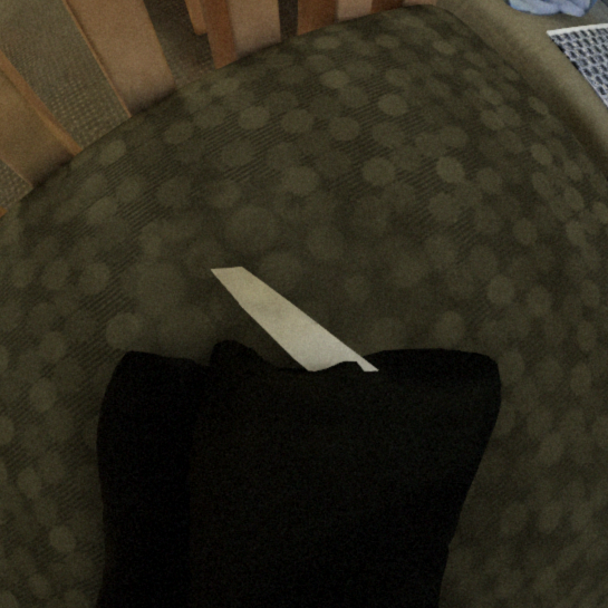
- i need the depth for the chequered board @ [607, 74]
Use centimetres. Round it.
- Around 52 cm
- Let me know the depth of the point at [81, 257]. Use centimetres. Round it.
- Around 15 cm
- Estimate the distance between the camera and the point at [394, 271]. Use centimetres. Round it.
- Around 15 cm
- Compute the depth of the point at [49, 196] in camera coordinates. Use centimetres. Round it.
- Around 16 cm
